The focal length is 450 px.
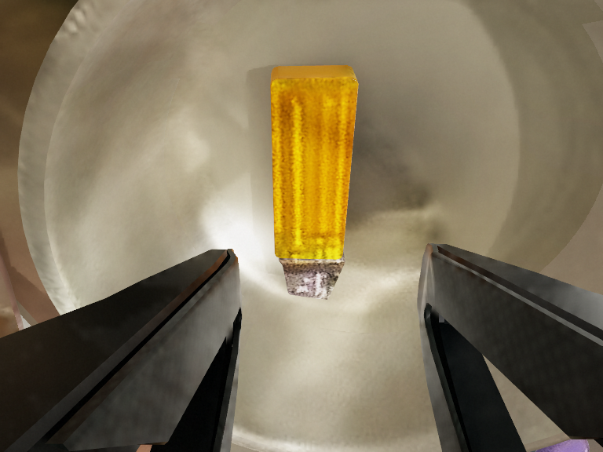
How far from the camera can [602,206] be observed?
14.0cm

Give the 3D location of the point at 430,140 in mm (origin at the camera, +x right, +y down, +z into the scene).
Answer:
(40, -27, 142)

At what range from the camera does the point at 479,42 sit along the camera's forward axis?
12.4cm

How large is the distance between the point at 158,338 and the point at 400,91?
115 mm

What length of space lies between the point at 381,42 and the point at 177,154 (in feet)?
0.23

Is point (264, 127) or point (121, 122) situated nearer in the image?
point (121, 122)

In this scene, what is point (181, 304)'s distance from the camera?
4.8 cm

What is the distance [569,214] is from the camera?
149 millimetres

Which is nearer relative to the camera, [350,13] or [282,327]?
[350,13]

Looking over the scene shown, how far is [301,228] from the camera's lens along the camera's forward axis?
0.15 meters

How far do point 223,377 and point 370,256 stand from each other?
0.11 metres

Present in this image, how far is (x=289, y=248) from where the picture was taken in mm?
153

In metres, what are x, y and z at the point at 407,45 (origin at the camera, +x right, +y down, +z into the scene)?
(0.029, -0.050, 0.125)

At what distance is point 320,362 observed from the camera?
0.18 m

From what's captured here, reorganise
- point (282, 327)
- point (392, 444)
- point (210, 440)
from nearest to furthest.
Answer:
point (210, 440)
point (392, 444)
point (282, 327)

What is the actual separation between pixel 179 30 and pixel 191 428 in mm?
87

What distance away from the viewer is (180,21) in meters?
0.10
